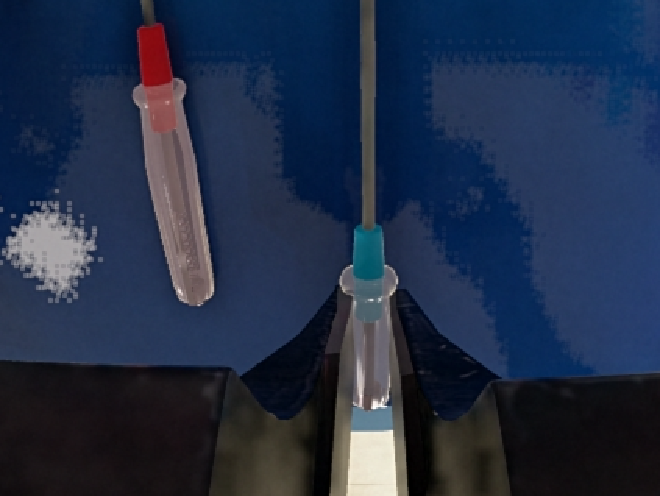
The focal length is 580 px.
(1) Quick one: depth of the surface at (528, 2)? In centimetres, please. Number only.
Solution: 13.0
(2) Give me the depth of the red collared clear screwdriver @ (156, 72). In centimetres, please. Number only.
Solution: 13.5
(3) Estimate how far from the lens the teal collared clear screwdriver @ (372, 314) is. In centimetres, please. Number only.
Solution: 14.0
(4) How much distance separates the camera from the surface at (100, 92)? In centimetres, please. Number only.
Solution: 14.8
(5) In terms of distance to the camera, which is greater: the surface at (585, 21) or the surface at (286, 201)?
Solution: surface at (286, 201)
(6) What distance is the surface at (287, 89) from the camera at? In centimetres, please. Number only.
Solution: 14.7
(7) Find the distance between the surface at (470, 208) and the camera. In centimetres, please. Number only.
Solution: 16.3
